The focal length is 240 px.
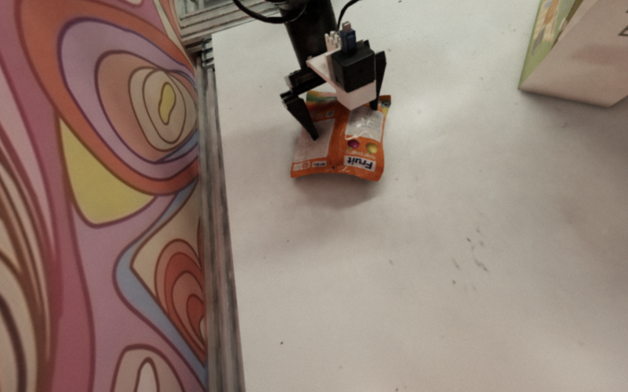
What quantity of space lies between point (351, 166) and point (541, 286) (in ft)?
0.809

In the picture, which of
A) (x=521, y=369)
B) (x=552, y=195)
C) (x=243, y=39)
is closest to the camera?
(x=521, y=369)

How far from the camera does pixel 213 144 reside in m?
0.415

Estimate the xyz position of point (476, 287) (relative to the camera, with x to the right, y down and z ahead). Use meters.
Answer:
(0.184, 0.103, 0.270)

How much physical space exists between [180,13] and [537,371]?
842mm

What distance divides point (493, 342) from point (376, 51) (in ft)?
1.449

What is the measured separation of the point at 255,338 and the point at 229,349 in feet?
0.157

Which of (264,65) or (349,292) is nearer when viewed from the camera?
(349,292)

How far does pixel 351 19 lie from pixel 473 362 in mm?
548

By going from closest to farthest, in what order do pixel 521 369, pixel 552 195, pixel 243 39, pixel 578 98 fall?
1. pixel 521 369
2. pixel 552 195
3. pixel 578 98
4. pixel 243 39

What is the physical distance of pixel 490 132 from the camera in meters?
0.329

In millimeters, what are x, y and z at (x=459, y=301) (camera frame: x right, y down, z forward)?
(162, 118, 267)

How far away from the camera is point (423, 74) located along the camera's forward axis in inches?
14.87

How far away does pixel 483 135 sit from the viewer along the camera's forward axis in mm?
329

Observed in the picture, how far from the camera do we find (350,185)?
333mm

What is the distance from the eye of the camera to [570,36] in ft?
0.878

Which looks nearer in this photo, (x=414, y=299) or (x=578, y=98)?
(x=414, y=299)

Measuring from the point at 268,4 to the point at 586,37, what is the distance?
1.695ft

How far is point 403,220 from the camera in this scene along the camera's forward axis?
30.6cm

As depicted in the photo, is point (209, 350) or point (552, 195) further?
point (209, 350)

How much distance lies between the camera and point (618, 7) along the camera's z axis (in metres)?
0.233

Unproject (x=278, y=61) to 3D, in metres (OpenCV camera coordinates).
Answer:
(-0.065, -0.248, 0.434)

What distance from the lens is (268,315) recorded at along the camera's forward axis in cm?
29.1
